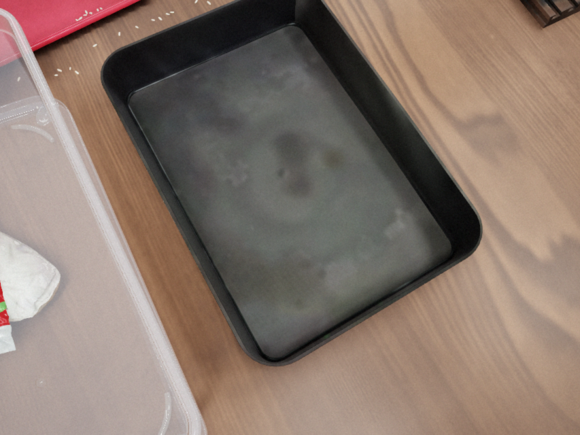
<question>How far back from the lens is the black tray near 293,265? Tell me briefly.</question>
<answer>Around 413 mm.</answer>
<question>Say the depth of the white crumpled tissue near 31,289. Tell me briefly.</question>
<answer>Looks like 380 mm.</answer>
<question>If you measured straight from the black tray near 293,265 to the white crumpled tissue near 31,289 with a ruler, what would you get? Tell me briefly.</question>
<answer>They're about 183 mm apart.</answer>
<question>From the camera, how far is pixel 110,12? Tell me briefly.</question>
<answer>It's 475 mm away.</answer>
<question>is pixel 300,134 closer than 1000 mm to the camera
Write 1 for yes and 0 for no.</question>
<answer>1</answer>
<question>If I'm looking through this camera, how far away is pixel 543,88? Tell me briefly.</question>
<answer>Estimated at 480 mm.</answer>
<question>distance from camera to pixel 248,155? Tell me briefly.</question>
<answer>Around 446 mm.</answer>
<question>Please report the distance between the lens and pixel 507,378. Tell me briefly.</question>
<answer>About 390 mm.</answer>
